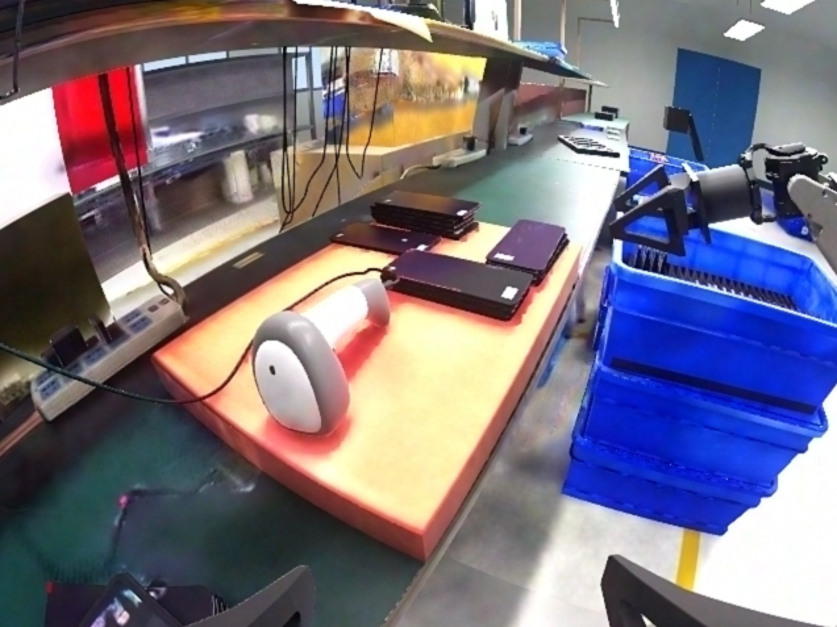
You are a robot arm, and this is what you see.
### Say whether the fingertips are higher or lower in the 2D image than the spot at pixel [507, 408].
The fingertips are lower in the 2D image.

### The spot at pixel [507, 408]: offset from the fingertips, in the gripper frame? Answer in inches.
The hand-frame displacement from the fingertips to the spot at pixel [507, 408] is 2.0 inches to the right, 1.7 inches down and 9.7 inches forward.

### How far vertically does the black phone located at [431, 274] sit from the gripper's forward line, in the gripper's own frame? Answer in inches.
Approximately 2.8 inches up.

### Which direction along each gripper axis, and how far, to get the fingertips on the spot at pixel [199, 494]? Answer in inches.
Using the gripper's own axes, the move from the fingertips to the spot at pixel [199, 494] is 8.9 inches to the left, 4.4 inches down and 6.7 inches forward.

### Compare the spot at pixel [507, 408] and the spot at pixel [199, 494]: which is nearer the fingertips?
The spot at pixel [507, 408] is nearest.

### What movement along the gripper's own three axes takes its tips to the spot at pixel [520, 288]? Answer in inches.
Move 3.0 inches to the right, 2.3 inches up and 13.3 inches forward.

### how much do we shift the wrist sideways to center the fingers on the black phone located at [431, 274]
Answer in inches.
Just about 0.8 inches to the left.

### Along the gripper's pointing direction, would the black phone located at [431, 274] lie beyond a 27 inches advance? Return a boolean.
false

